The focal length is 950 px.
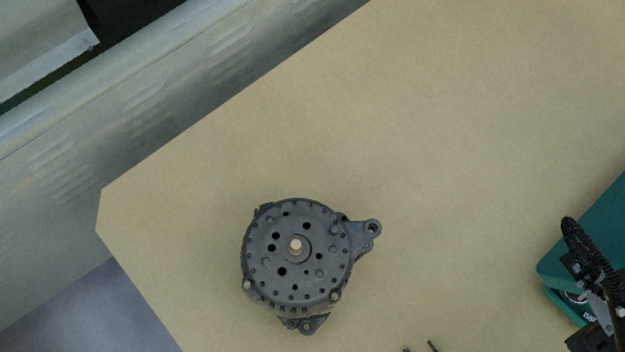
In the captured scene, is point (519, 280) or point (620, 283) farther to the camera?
point (519, 280)

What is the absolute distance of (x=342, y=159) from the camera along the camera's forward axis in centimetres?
128.3

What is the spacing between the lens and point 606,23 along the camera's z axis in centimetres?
134.8

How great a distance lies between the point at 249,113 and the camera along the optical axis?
129.8 centimetres

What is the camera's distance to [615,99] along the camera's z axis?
4.320 feet

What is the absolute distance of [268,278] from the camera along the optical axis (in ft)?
3.595

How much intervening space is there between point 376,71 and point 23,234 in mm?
589

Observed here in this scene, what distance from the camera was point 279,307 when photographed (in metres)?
1.109

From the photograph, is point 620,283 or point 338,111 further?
point 338,111

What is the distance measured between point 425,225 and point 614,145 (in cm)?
28.6

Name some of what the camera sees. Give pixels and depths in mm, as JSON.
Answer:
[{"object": "grey metal machine component", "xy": [327, 243], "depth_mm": 1107}, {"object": "grey alternator", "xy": [285, 319], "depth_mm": 1167}]

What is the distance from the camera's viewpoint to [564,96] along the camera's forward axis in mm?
1316

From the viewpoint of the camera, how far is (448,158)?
1287mm

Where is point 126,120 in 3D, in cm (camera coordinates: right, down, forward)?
(-25.7, -7.7, 131.9)

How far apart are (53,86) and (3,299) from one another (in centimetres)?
71.4

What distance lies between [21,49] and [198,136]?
0.254m

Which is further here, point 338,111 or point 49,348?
point 49,348

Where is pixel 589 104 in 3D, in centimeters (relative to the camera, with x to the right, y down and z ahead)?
(38.4, -9.9, 131.4)
